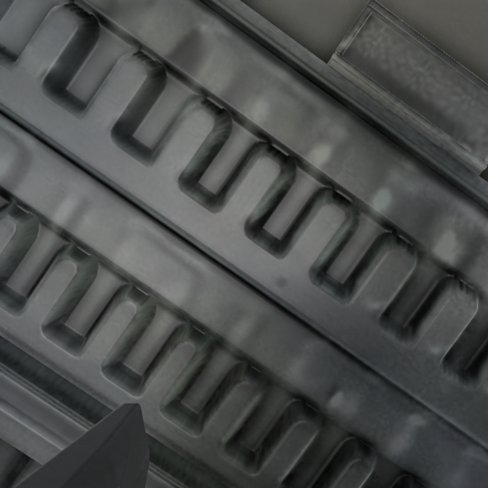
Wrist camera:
In the photo, point <0, 447> is found to the left of the gripper.
Relative to where the jaws point in the wrist view, point <35, 445> is 0.044 meters down.
To bring the jaws onto point <0, 447> vertically in the wrist view, the gripper should travel 0.052 meters down.
